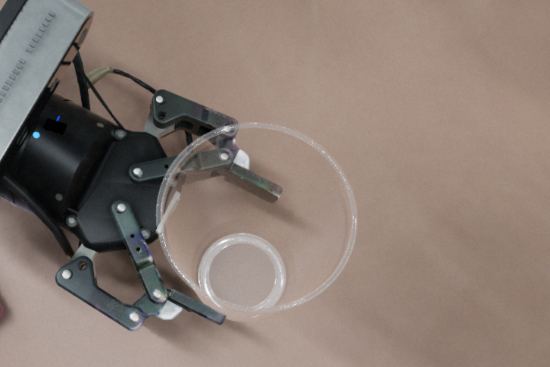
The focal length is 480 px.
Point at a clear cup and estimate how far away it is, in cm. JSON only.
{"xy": [278, 237], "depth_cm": 35.8}
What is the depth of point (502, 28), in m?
0.429
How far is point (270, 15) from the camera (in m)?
0.424
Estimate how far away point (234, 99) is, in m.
0.404
